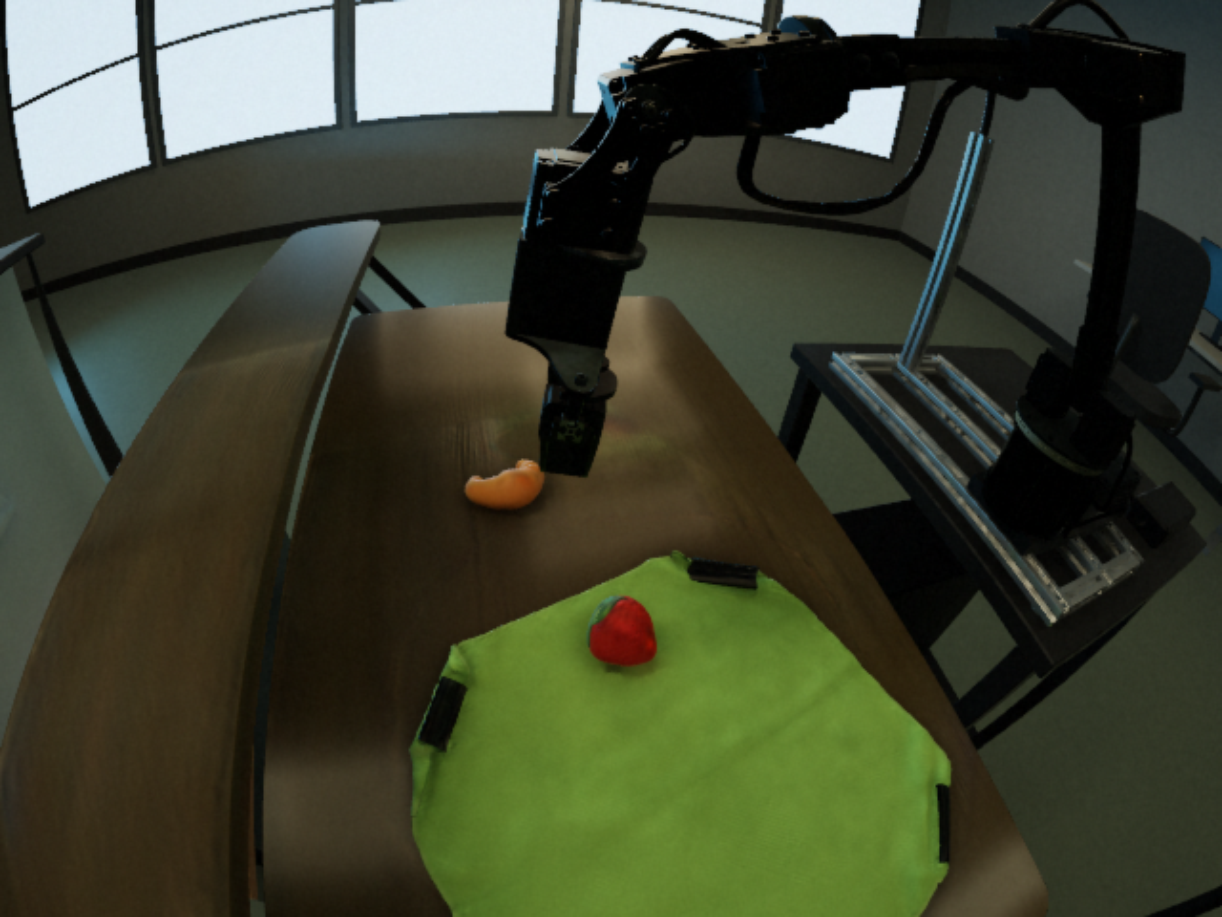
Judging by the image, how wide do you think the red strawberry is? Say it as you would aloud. forty-one millimetres
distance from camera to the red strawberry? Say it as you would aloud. three hundred six millimetres
